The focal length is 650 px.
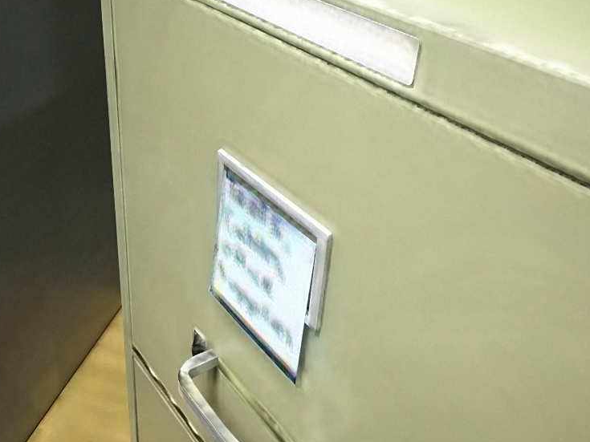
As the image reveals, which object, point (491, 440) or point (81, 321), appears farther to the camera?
point (81, 321)

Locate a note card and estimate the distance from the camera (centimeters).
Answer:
[272, 270], 30.9 centimeters

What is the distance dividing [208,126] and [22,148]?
565mm

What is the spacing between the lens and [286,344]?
31.3cm

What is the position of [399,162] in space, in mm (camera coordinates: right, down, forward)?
(36, -20, 228)

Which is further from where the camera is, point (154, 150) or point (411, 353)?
point (154, 150)

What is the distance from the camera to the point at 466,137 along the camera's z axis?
0.202 meters

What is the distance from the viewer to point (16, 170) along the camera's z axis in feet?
2.637

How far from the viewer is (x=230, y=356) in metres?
0.384

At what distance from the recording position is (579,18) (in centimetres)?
22.6

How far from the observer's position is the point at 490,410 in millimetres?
225

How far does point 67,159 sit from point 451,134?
2.678ft

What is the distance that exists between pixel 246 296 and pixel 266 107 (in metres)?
0.103

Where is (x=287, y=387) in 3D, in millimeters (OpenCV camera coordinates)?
(-4, 86, 337)

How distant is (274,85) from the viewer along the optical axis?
276mm

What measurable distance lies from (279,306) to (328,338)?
1.20 inches

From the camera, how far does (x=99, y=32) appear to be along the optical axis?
37.41 inches

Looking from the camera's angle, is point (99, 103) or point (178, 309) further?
point (99, 103)
